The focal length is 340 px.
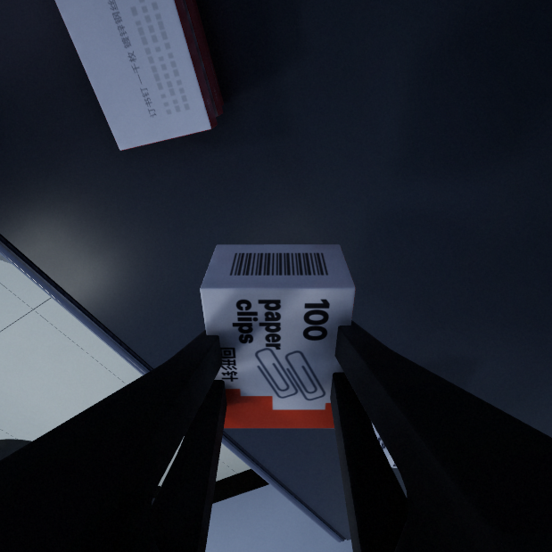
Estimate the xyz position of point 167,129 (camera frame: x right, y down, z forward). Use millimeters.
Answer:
(-39, -53, 122)

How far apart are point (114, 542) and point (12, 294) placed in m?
1.631

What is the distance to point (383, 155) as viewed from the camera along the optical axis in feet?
0.535

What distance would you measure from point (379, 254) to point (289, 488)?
9.95 inches

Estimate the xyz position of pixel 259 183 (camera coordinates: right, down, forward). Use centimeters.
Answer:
(-0.8, -4.7, 17.1)

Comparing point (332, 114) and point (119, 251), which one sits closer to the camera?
point (332, 114)

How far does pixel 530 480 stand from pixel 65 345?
1719 mm

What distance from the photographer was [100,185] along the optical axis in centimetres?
17.2

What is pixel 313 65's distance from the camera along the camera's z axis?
145mm

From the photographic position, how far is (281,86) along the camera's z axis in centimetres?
14.9

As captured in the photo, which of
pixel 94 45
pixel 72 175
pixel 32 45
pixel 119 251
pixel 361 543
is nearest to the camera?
pixel 361 543

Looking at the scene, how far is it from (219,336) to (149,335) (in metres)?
0.156

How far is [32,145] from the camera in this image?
0.536 ft

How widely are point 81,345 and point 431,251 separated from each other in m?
1.594

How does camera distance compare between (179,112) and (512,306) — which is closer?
(179,112)

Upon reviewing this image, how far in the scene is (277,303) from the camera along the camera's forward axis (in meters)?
0.080

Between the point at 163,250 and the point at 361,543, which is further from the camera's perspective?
the point at 163,250

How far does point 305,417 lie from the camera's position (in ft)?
0.333

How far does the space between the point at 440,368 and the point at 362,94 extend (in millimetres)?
186

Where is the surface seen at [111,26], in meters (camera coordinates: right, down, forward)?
(-0.052, -0.079, 0.107)

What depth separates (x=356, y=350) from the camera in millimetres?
68

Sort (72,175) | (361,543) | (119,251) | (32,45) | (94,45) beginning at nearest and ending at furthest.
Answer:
(361,543) < (94,45) < (32,45) < (72,175) < (119,251)

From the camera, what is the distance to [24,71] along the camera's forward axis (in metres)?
0.148
